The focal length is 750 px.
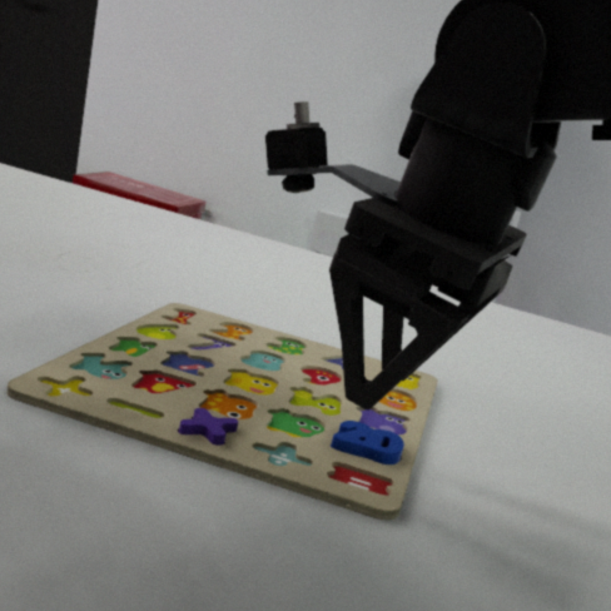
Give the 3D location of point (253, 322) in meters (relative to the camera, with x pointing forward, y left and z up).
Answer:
(0.637, 0.044, -0.014)

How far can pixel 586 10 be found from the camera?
29.9cm

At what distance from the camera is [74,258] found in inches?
28.01

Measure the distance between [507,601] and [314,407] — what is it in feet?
0.592

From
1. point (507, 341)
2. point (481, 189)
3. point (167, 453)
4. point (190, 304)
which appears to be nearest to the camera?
point (481, 189)

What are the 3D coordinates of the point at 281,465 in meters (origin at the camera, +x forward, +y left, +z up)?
(0.398, 0.013, -0.084)

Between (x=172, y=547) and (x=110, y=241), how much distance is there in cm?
54.4

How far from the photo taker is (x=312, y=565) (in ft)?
1.060

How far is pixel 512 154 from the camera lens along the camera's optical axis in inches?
13.11

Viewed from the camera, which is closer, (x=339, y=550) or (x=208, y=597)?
(x=208, y=597)

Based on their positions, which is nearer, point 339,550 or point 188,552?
point 188,552

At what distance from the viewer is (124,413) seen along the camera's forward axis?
0.411m

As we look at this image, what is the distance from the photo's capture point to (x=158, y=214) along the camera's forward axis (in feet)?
3.297

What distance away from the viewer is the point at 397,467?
417mm

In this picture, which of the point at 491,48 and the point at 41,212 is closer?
the point at 491,48

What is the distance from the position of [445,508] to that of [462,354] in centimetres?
29.3

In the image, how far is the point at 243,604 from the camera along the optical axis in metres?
0.290

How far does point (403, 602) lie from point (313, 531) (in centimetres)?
5.6

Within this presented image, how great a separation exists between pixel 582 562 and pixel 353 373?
146mm

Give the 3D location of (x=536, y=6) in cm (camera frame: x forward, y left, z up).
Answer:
(30.7, -9.5, 12.2)

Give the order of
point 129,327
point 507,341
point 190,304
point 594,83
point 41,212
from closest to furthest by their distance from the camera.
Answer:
point 594,83 → point 129,327 → point 190,304 → point 507,341 → point 41,212

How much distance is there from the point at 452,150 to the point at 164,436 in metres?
0.205

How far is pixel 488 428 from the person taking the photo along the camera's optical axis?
0.516 meters
